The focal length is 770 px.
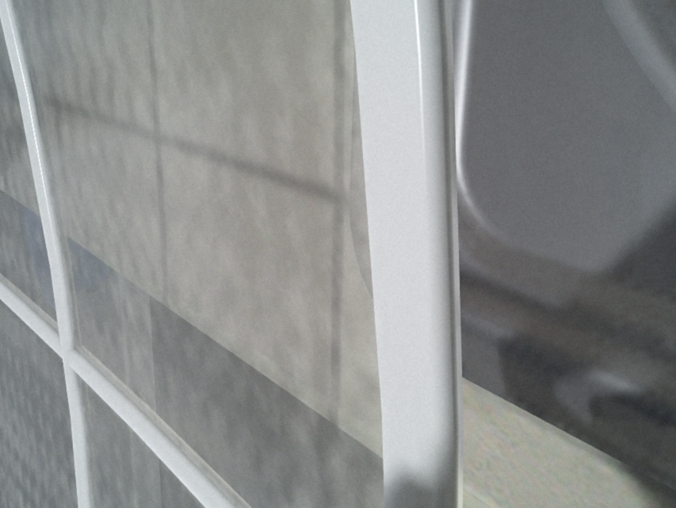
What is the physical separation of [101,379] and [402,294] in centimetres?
9.1

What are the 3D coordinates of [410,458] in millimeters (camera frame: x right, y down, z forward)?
(6, 16, 60)

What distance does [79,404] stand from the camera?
0.147 meters

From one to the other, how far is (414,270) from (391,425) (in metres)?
0.015

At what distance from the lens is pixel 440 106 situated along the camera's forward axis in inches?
1.90

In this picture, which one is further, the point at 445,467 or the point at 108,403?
the point at 108,403

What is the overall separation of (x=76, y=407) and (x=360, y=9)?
0.118m

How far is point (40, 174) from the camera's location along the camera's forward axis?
0.431 feet

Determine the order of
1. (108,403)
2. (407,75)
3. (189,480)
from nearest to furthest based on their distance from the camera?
1. (407,75)
2. (189,480)
3. (108,403)

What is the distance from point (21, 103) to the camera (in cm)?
12.9

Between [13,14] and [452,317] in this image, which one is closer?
[452,317]

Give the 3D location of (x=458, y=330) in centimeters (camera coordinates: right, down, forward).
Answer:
(0.9, 0.6, 5.6)

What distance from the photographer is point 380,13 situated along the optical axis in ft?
0.157

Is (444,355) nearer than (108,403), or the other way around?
(444,355)

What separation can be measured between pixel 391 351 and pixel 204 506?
0.190 feet

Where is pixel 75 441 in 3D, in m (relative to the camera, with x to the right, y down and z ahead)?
(-0.051, 0.036, 0.150)

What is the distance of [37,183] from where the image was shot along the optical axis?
133 millimetres

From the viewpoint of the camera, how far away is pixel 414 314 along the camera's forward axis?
0.178ft

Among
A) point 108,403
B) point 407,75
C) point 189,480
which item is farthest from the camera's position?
point 108,403

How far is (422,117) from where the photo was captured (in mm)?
48

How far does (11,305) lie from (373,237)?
135 millimetres

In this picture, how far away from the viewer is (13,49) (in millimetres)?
124
